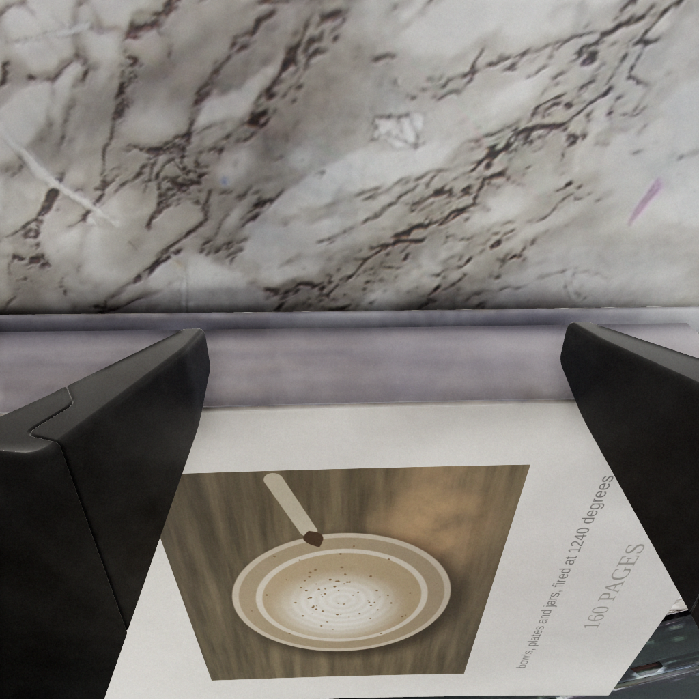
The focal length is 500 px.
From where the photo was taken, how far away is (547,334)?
0.142 meters

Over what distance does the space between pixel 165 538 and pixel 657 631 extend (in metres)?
0.263

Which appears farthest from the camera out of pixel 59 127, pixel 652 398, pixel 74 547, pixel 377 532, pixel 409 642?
pixel 409 642

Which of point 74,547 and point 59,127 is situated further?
point 59,127

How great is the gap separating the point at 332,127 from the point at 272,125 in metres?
0.014

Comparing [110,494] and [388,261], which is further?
[388,261]

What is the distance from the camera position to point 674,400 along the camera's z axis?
0.080 m

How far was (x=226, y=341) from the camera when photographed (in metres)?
0.137

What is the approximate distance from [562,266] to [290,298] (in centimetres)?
7.5

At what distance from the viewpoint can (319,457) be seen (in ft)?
0.387

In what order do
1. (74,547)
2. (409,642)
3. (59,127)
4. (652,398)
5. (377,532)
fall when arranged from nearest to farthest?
(74,547) → (652,398) → (59,127) → (377,532) → (409,642)

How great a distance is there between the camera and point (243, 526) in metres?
0.132

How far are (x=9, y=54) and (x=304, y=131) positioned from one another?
2.45 inches

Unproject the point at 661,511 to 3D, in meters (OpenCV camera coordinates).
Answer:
(0.053, 0.027, 0.085)

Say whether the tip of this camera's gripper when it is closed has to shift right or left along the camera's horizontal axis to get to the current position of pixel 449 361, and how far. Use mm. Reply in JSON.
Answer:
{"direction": "right", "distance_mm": 18}

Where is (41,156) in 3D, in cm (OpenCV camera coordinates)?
(-7.1, -4.5, 11.7)

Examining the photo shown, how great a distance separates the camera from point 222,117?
0.113 meters

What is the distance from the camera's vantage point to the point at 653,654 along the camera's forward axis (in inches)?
10.93

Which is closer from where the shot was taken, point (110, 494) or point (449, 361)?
point (110, 494)

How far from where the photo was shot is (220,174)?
0.120 metres

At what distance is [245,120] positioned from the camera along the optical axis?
113 millimetres

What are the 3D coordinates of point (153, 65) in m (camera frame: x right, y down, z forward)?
(-0.041, -0.060, 0.107)

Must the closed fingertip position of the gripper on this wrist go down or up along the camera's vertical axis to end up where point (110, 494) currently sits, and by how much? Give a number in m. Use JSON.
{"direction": "down", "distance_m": 0.021}

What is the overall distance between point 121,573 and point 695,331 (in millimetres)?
155

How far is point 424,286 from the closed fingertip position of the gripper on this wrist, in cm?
3.4

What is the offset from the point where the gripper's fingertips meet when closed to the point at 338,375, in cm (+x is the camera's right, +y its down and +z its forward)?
(-1.1, 0.7, 1.3)

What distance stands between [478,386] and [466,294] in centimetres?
3.1
